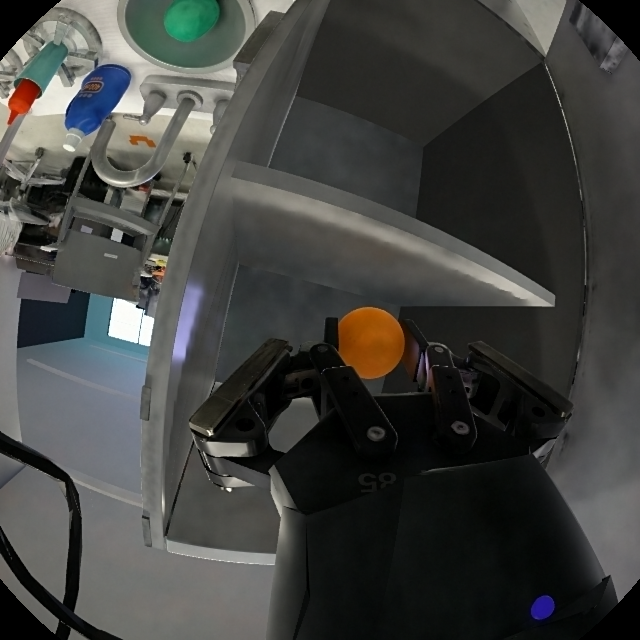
Calculate the distance from the faucet spout located at column 174, row 123 to the blue detergent bottle located at column 88, row 114. In centimeters, please. Format: JSON Answer: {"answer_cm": 11.6}
Say how far pixel column 169, row 141 is from the faucet handle located at column 153, row 100. In centimeters, please. Format: JSON Answer: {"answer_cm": 7.8}
i need the depth for the blue detergent bottle located at column 88, row 114
In centimeters, please. Format: JSON Answer: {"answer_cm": 19.0}
What's the camera depth reading for the faucet handle located at column 153, row 100 in centimeters? Format: JSON Answer: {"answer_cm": 24.2}
Please give distance of pixel column 325, row 137 from pixel column 352, row 136. In centimeters, please. Format: JSON Answer: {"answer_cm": 4.6}
Estimate the camera's range to the faucet spout located at column 174, row 123. In centimeters, please. Format: JSON Answer: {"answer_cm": 25.7}
